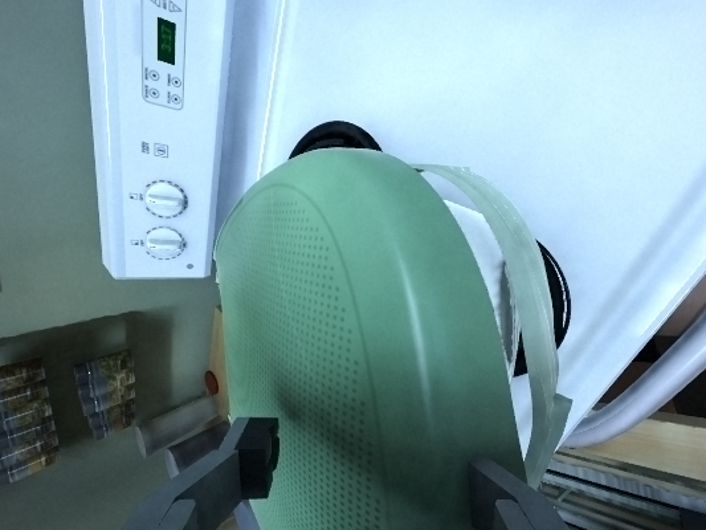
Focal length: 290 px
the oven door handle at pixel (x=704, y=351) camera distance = 28.3 cm
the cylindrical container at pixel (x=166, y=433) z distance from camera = 75.5 cm
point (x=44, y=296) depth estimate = 50.1 cm
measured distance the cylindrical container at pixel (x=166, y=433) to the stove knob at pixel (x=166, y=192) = 68.6 cm
